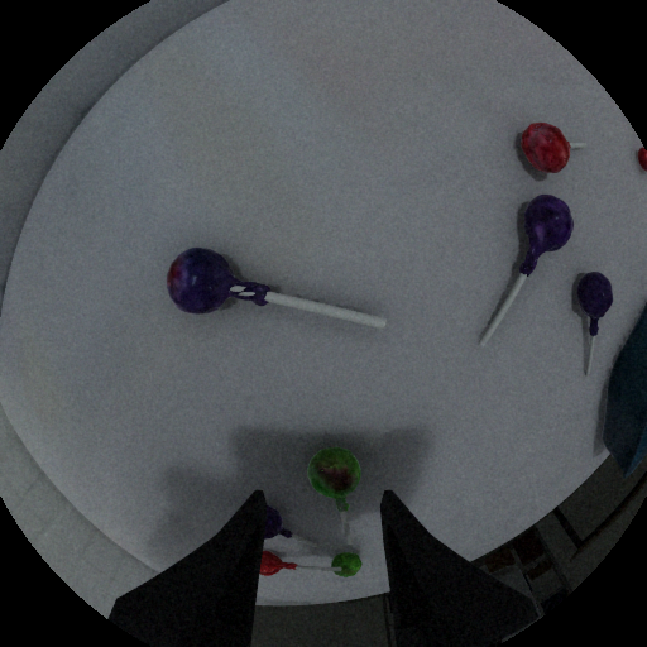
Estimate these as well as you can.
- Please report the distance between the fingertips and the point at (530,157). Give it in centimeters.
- roughly 18.5 cm
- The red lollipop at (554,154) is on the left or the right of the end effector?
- Hmm, right.
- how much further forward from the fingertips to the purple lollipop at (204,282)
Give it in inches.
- 0.6 in along the approach axis.
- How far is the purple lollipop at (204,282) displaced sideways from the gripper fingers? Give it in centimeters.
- 4.1 cm left or so.
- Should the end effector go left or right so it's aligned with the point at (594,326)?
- My answer: right.
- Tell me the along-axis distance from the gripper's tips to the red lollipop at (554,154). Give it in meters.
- 0.015 m along the approach axis.
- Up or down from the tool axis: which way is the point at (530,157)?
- The gripper should go up.
